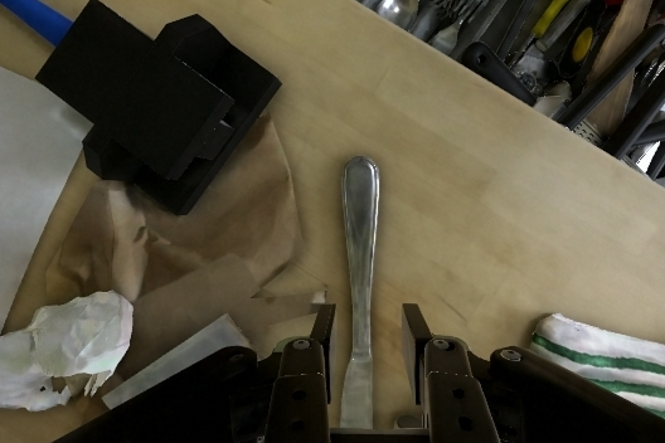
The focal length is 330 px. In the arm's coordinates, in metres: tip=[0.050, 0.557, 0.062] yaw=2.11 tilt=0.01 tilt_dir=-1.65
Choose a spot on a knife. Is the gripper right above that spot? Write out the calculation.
Knife: at (354, 204)
Where the gripper would land: (367, 285)
Error right in the picture ≈ -0.008 m
Error up in the picture ≈ 0.050 m
Picture right, in the arm's axes = (cos(yaw), sin(yaw)) = (cos(2.11), sin(2.11)) = (-0.513, 0.858)
Picture up, in the arm's axes = (-sin(yaw), cos(yaw)) = (-0.858, -0.513)
Move = error right × picture right + error up × picture up = -0.008 × (-0.513, 0.858) + 0.050 × (-0.858, -0.513) = (-0.039, -0.033) m
Target = tip + move = (0.050, 0.557) + (-0.039, -0.033) = (0.011, 0.524) m
Length of the move = √((-0.039)² + (-0.033)²) = 0.051 m
Lined up (within 0.02 m)? 0.051 ≥ 0.02, so no
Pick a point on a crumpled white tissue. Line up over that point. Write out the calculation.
Crumpled white tissue: at (14, 378)
Where the gripper would land: (367, 285)
Error right in the picture ≈ -0.214 m
Error up in the picture ≈ -0.056 m
Picture right, in the arm's axes = (cos(yaw), sin(yaw)) = (cos(2.11), sin(2.11)) = (-0.513, 0.858)
Picture up, in the arm's axes = (-sin(yaw), cos(yaw)) = (-0.858, -0.513)
Move = error right × picture right + error up × picture up = -0.214 × (-0.513, 0.858) + (-0.056) × (-0.858, -0.513) = (0.158, -0.155) m
Target = tip + move = (0.050, 0.557) + (0.158, -0.155) = (0.208, 0.402) m
Length of the move = √(0.158² + (-0.155)²) = 0.221 m
Lined up before moving (within 0.02 m)? 0.221 ≥ 0.02, so no
